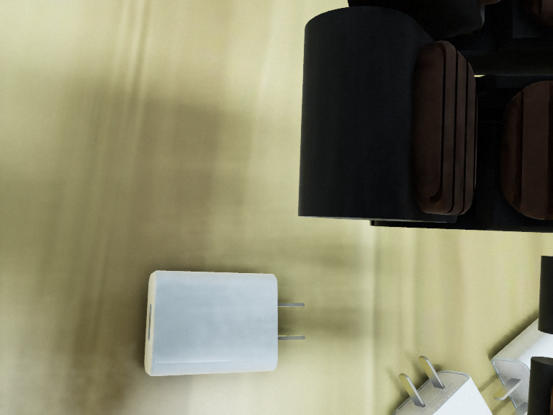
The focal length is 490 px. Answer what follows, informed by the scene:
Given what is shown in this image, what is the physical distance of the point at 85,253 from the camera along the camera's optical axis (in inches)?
7.25

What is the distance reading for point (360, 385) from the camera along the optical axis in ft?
0.700

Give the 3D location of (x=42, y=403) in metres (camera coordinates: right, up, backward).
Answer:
(-0.081, -0.068, -0.169)

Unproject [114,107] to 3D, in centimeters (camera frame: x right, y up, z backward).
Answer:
(-6.7, 4.1, -20.0)

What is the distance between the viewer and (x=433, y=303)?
23.6cm

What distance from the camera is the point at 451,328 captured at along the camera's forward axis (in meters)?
0.237

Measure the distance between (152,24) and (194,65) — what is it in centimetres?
2.5

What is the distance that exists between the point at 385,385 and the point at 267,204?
0.097 metres

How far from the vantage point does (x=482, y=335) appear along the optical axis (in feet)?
0.795

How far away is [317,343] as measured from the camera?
210mm

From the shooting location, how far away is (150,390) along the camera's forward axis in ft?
0.598

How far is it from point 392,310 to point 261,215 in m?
0.076

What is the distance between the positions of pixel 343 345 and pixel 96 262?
110 millimetres

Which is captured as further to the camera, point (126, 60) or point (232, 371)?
point (126, 60)

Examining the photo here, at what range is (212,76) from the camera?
219 mm

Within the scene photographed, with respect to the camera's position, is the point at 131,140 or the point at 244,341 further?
the point at 131,140

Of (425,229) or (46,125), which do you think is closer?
(46,125)
